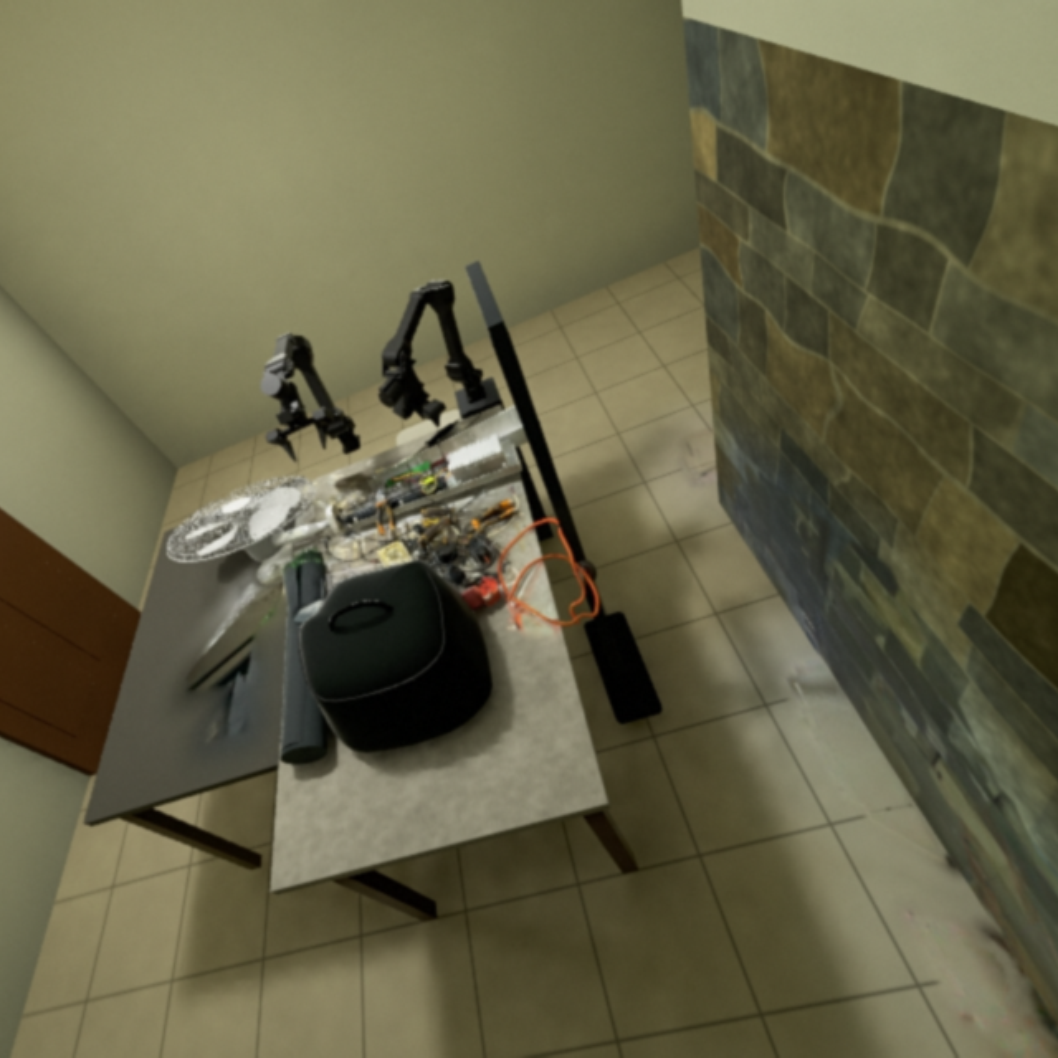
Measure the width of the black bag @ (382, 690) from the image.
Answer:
~38.9 cm
